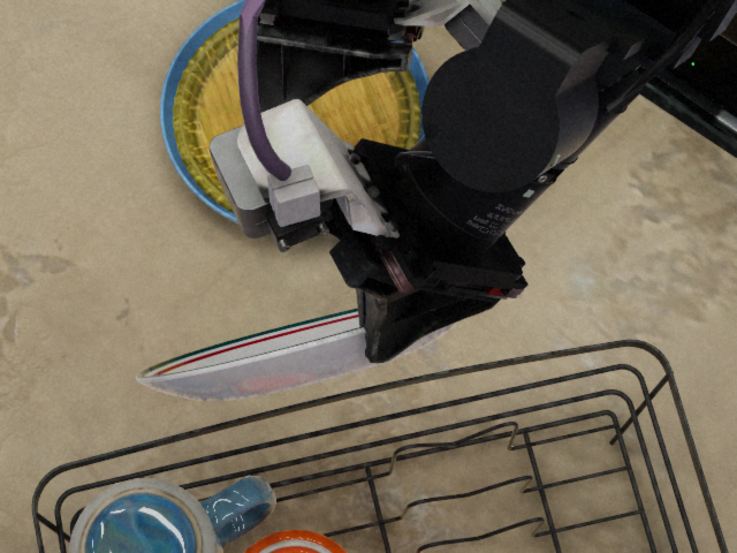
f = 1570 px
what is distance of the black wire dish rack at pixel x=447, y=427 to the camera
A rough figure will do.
1.02m

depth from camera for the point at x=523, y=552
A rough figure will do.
1.05m

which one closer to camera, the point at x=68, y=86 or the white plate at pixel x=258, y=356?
the white plate at pixel x=258, y=356

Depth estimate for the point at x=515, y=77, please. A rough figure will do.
0.59m

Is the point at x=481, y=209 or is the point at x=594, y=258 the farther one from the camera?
the point at x=594, y=258

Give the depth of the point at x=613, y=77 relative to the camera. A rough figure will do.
0.65m

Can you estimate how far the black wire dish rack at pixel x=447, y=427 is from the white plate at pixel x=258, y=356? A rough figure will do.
0.28m

